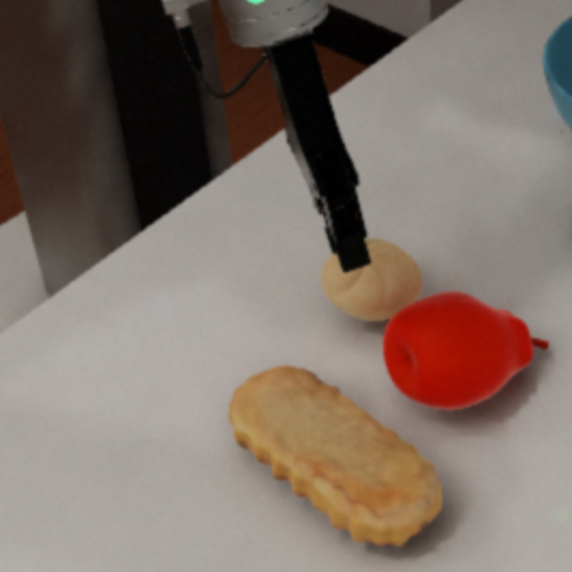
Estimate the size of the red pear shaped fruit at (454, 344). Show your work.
True size: about 8.1 cm
Opposite edges: (400, 391), (498, 308)
Apparent size = sqrt((498 - 400)^2 + (391 - 308)^2) = 128 px
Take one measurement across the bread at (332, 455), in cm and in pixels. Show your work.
True size: about 6.4 cm
Opposite edges: (299, 496), (367, 413)
Apparent size = sqrt((367 - 299)^2 + (496 - 413)^2) = 107 px
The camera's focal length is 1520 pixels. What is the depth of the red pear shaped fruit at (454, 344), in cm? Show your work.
Depth = focal length * true size / apparent size = 1520 * 8.1 / 128 = 96.2 cm
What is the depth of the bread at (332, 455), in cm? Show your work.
Depth = focal length * true size / apparent size = 1520 * 6.4 / 107 = 90.9 cm
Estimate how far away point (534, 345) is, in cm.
96.0
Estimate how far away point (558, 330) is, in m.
0.985
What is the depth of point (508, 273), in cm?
102.8
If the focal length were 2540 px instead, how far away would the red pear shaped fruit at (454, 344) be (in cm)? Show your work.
Depth = focal length * true size / apparent size = 2540 * 8.1 / 128 = 160.7 cm
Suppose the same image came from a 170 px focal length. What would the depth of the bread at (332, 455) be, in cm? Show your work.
Depth = focal length * true size / apparent size = 170 * 6.4 / 107 = 10.2 cm
